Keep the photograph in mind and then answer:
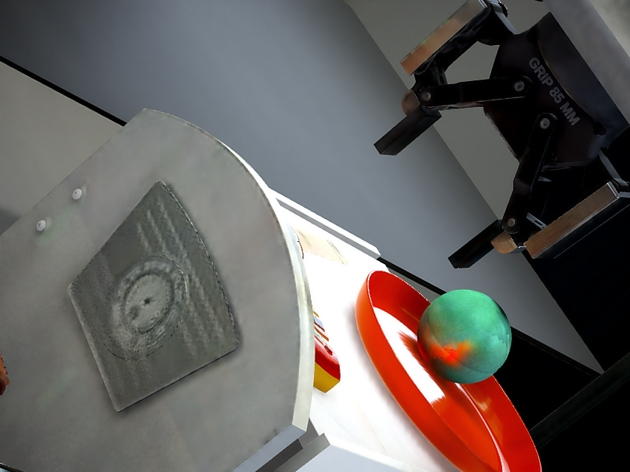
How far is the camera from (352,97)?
7.611ft

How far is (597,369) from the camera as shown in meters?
2.417

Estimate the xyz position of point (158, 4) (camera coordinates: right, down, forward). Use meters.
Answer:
(-0.165, -0.244, 1.837)

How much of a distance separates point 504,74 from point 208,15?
3.503ft

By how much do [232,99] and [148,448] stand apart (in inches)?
34.76

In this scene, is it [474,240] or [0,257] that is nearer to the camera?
[474,240]

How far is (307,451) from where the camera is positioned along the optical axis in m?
0.966

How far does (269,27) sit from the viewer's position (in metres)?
2.196

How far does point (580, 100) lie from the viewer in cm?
91.2

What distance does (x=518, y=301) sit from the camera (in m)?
2.303

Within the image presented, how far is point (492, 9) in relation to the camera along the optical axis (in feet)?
3.158

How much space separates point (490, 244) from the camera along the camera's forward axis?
0.968m

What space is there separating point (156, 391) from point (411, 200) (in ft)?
4.020

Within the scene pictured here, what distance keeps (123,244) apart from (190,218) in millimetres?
49

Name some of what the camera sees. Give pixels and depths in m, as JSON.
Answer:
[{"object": "green ball", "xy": [451, 346], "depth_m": 1.203}]

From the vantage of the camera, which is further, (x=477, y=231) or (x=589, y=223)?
(x=477, y=231)

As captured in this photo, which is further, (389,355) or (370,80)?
(370,80)

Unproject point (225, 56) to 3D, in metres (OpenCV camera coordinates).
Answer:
(-0.099, -0.198, 1.920)
